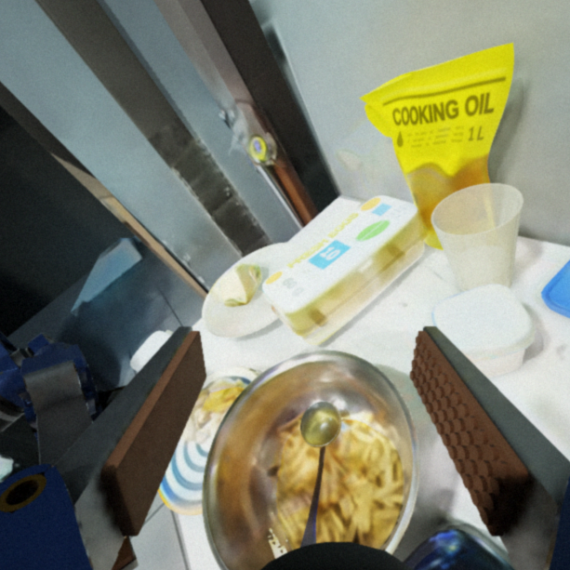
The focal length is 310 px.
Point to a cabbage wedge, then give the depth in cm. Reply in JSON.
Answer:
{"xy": [237, 278], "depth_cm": 60.1}

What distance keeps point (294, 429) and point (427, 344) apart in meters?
0.334

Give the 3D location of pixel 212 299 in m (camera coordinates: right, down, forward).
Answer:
(-0.152, 0.034, 0.679)

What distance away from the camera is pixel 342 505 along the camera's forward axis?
0.299 m

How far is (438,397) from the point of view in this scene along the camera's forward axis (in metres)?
0.086

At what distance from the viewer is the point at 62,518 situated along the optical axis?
4.6cm

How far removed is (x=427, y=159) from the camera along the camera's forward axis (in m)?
0.364

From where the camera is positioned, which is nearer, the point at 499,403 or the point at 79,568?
the point at 79,568

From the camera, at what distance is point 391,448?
0.310 m

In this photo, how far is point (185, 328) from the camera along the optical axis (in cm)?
10.7

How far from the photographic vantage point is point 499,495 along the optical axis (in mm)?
58

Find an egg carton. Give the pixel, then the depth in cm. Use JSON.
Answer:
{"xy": [308, 283], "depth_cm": 41.9}

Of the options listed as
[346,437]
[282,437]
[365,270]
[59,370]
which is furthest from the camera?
[365,270]

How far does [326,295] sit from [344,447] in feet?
0.607

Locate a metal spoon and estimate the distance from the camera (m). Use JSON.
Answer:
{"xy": [324, 416], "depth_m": 0.369}

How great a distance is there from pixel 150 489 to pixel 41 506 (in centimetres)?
2.8

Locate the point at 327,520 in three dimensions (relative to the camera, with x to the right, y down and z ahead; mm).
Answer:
(44, 233, 297)

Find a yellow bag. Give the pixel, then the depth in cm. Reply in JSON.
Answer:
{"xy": [430, 136], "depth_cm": 34.9}

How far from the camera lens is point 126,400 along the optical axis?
0.075m

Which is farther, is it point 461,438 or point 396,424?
point 396,424

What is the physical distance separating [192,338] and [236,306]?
0.550 meters
